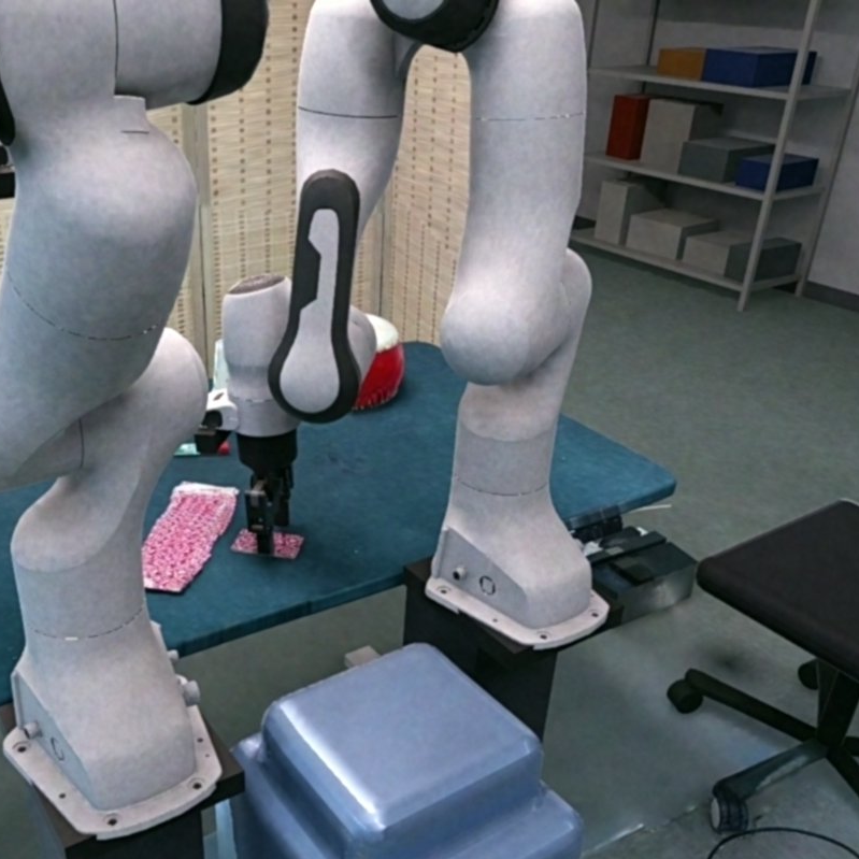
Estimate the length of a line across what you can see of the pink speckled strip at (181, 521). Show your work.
Actual span ≈ 9.7 cm
Endpoints: (157, 519), (226, 525)
Span in pixels = √((226 - 157)² + (525 - 519)²) = 69 px
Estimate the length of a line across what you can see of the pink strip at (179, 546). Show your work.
Actual span ≈ 8.9 cm
Endpoints: (144, 542), (210, 550)
Span in pixels = √((210 - 144)² + (550 - 542)²) = 66 px
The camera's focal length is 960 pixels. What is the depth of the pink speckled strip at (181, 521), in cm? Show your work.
Distance from the camera = focal length · actual span / span in pixels = 960 · 9.7 / 69 = 135.0 cm
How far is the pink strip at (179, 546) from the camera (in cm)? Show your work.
Distance from the camera = focal length · actual span / span in pixels = 960 · 8.9 / 66 = 129.5 cm
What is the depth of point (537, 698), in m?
1.239
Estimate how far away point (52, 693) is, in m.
0.842
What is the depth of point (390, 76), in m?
0.931
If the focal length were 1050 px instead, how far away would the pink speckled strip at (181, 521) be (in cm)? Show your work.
Distance from the camera = focal length · actual span / span in pixels = 1050 · 9.7 / 69 = 147.6 cm
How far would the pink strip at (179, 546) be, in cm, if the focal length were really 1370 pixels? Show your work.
Distance from the camera = focal length · actual span / span in pixels = 1370 · 8.9 / 66 = 184.7 cm
